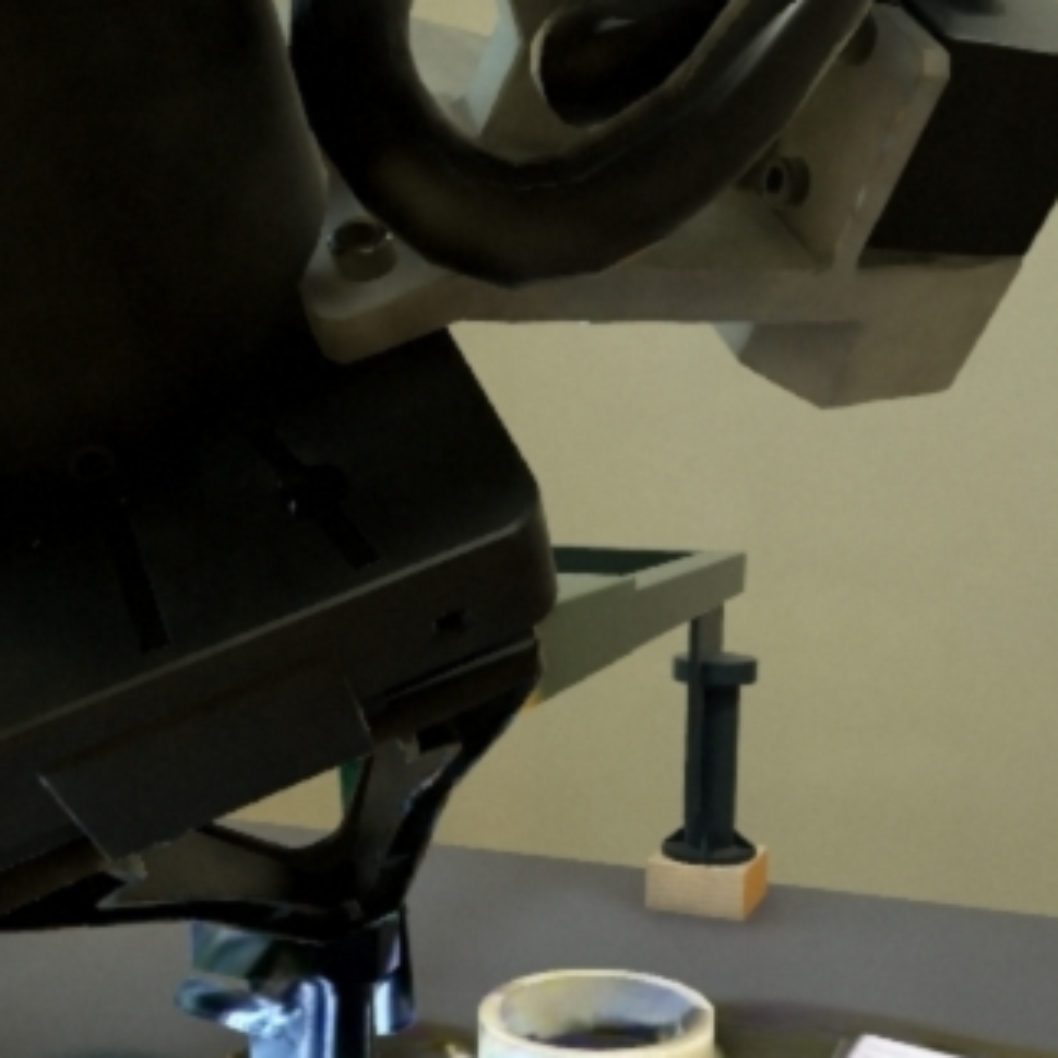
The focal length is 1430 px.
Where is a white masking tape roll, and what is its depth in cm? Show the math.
Pixel: (686, 1023)
Endpoints: (478, 1048), (713, 1048)
Size in the image = 713 − 478 = 235 px
Actual size ≈ 8.5 cm
Distance from the camera = focal length × actual size / size in the image = 1430 × 8.5 / 235 = 51.7 cm
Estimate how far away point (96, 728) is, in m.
0.11
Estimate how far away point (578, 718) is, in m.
1.33
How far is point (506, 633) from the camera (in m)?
0.12
